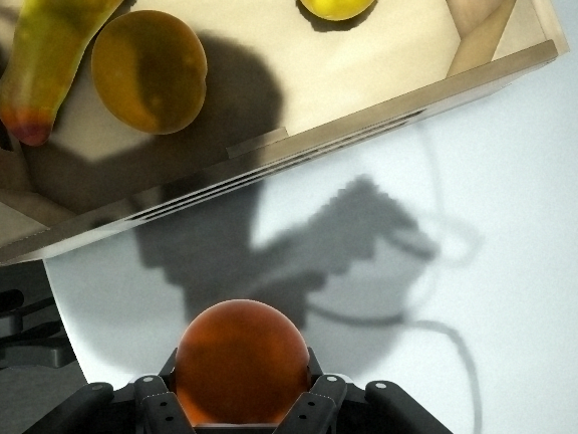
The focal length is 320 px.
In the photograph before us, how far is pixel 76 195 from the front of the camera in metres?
0.189

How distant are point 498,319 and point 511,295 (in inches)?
0.67

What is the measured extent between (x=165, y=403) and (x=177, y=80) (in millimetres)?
136

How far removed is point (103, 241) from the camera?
196 millimetres

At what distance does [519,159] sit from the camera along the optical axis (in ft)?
0.722

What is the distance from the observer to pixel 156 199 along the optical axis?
0.148 meters

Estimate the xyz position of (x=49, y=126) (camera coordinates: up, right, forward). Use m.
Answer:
(0.054, -0.143, 0.175)

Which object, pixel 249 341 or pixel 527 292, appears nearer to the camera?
pixel 249 341

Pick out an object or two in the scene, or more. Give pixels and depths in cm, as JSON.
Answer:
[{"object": "yellow round fruit", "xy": [126, 76], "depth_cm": 14.1}, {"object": "yellow banana toy", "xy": [50, 55], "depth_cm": 16.3}]

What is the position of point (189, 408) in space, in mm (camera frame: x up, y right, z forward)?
(-84, -45, 137)

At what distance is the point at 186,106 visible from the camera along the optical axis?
0.523 feet

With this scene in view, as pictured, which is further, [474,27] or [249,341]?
[474,27]

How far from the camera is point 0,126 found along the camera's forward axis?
178 millimetres

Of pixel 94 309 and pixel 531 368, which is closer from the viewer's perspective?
pixel 94 309

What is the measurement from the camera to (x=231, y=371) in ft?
0.436

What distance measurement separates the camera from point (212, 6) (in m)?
0.198

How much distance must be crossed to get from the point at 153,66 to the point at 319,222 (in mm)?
128

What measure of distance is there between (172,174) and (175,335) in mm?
103
